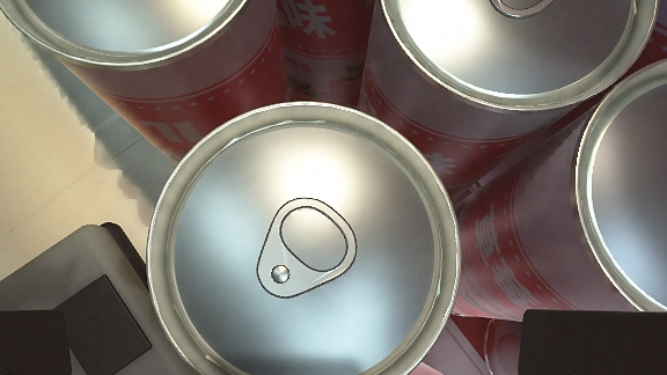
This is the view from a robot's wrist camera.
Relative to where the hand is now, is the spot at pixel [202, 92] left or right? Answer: left
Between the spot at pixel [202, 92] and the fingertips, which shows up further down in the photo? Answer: The fingertips
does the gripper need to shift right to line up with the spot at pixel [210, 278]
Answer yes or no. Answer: No
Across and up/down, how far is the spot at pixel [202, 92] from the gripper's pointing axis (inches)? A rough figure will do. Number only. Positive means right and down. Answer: (-1, -2)
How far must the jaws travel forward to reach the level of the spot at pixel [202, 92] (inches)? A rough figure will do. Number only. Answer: 3
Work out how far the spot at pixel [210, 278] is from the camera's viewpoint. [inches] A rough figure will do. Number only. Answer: 4
